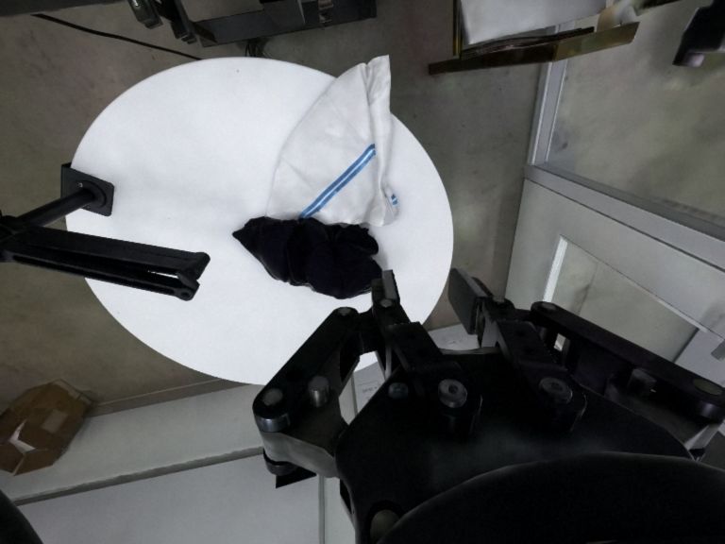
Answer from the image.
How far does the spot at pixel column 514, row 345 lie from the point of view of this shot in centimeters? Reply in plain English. The z-distance from the camera to the spot at pixel column 514, row 345 is 9.1 centimetres.
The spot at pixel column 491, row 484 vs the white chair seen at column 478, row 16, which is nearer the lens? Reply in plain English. Between the white chair seen at column 478, row 16 and the spot at pixel column 491, row 484, the nearer to the camera turns out to be the spot at pixel column 491, row 484.
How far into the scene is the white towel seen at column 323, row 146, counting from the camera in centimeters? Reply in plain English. In camera coordinates, the white towel seen at column 323, row 146 has a depth of 55.9 centimetres.
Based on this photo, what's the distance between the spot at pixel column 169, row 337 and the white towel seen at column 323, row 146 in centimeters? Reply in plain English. The 3D distance between the spot at pixel column 169, row 337 and the white towel seen at column 323, row 146 comes to 67.2 centimetres.
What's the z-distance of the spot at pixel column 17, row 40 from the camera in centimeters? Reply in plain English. The spot at pixel column 17, row 40 has a depth from the camera of 93.5 centimetres.
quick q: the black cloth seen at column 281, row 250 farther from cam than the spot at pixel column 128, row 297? No
